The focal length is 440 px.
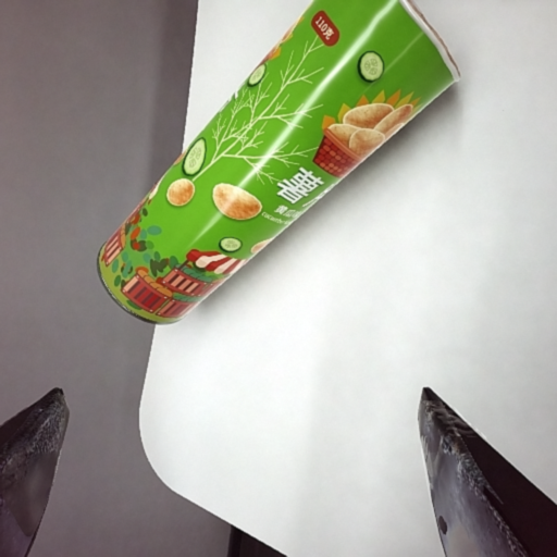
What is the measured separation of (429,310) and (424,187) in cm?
6.2

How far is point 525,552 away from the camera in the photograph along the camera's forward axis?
6.6cm

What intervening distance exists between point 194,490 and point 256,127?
252 millimetres

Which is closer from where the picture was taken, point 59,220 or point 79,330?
point 59,220

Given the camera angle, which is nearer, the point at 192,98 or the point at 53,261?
the point at 192,98

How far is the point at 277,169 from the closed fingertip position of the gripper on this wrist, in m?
0.118

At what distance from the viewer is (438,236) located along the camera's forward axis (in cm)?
21.6

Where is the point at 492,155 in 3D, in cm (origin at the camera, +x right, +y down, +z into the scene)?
(9.9, -5.7, 20.2)

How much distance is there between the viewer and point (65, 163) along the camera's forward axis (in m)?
0.584

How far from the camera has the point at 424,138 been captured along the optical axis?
0.218 m

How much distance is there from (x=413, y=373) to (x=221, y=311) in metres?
0.131

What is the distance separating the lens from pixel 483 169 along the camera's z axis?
0.204 meters

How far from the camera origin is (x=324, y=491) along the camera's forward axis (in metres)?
0.254

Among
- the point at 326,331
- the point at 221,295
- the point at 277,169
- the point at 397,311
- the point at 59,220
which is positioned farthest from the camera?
the point at 59,220

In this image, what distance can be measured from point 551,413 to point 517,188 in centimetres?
10.1

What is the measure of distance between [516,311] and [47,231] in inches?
22.35

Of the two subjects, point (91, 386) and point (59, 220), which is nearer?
point (59, 220)

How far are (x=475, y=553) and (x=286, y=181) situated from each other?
157mm

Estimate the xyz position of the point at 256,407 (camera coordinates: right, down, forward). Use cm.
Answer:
(-1.4, 8.2, 27.9)

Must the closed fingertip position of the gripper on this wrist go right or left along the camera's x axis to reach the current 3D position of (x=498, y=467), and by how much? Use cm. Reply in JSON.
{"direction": "right", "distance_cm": 5.0}

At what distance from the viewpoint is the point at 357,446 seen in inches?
9.52

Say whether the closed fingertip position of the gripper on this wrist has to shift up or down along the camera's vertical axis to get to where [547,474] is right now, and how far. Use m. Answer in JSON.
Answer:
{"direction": "down", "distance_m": 0.055}

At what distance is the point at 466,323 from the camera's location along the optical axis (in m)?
0.210

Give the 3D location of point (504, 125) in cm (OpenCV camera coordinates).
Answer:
(10.3, -7.0, 19.9)

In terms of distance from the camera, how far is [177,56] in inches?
27.76

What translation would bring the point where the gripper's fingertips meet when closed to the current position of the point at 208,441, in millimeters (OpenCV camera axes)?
(-40, 81, 193)

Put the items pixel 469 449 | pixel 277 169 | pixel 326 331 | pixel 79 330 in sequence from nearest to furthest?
pixel 469 449
pixel 277 169
pixel 326 331
pixel 79 330
